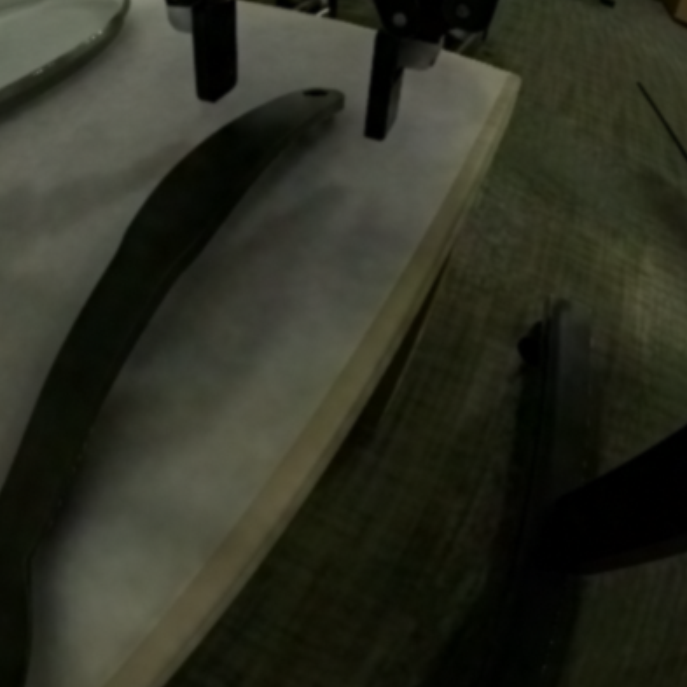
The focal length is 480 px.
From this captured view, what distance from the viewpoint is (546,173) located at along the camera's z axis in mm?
867

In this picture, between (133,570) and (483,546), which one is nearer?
(133,570)

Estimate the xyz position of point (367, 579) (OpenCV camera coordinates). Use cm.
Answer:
(3.3, 26.6, 49.6)

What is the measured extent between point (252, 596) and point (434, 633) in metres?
0.201

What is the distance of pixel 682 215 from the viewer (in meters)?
0.848

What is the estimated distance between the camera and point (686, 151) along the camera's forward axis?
96.6 cm

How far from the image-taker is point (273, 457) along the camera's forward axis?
0.116 m

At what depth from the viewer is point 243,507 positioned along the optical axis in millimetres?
109

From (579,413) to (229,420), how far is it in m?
0.522

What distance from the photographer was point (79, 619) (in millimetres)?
89

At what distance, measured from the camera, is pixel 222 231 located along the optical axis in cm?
15.0

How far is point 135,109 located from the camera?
0.183 meters

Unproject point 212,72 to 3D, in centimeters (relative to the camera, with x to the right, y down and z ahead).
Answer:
(-4.7, -9.7, 14.7)

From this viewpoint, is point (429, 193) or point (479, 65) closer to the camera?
point (429, 193)

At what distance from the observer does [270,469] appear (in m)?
0.114

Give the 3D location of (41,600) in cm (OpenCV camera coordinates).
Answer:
(-6.8, 6.7, 8.9)

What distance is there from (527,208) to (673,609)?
27.62 inches

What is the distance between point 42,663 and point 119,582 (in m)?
0.031

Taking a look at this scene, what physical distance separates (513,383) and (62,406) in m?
0.612

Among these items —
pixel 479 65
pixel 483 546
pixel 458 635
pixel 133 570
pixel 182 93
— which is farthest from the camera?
pixel 483 546

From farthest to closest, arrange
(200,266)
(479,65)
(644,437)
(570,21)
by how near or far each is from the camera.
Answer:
(570,21) → (644,437) → (479,65) → (200,266)

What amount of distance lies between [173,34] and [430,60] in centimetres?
19.1

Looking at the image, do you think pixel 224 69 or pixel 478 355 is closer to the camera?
pixel 224 69
